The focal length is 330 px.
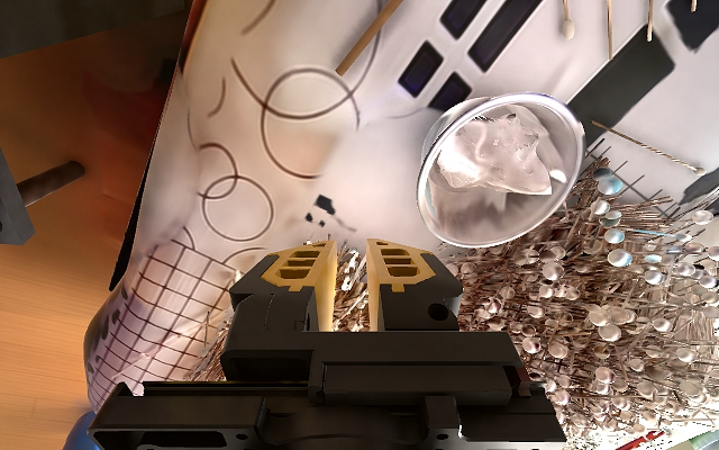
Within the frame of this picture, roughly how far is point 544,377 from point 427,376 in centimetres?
22.1

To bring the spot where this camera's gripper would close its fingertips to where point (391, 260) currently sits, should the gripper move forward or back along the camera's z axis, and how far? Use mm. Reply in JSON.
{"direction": "back", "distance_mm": 36}

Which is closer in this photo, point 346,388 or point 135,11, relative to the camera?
point 346,388

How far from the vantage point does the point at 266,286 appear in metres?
0.102

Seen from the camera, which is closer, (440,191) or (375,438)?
(375,438)

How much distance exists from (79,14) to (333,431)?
0.335 metres

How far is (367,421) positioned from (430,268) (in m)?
0.058

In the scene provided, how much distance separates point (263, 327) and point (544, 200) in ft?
0.546

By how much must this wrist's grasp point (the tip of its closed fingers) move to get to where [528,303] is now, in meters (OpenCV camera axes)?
(0.114, 0.038, 0.053)

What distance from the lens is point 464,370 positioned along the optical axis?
2.94 inches

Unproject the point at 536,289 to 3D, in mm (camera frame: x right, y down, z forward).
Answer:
(121, 44, 230)

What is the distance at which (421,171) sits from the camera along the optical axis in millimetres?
158

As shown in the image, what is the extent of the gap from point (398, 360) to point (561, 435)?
35mm

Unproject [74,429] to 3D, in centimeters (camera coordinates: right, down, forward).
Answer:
(-83.0, 59.4, 97.5)

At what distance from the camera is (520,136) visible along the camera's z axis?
0.166 m

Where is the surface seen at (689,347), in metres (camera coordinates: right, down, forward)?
(0.254, 0.094, 0.258)

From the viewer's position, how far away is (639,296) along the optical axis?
0.706 feet

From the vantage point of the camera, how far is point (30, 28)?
0.672 ft

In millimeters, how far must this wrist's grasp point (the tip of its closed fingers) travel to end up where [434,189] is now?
70

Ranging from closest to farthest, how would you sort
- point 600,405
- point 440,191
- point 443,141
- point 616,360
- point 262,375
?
point 262,375, point 443,141, point 440,191, point 616,360, point 600,405

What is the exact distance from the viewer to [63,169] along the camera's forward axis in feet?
1.788

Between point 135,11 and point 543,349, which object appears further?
point 135,11

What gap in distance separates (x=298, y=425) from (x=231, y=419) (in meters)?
0.013

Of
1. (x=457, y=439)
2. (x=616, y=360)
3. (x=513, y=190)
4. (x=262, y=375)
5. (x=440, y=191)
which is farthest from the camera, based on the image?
(x=616, y=360)

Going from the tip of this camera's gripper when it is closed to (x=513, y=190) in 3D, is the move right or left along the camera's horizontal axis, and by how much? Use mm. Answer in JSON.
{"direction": "right", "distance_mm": 85}

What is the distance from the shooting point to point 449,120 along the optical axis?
161 mm

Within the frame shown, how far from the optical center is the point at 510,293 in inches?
8.71
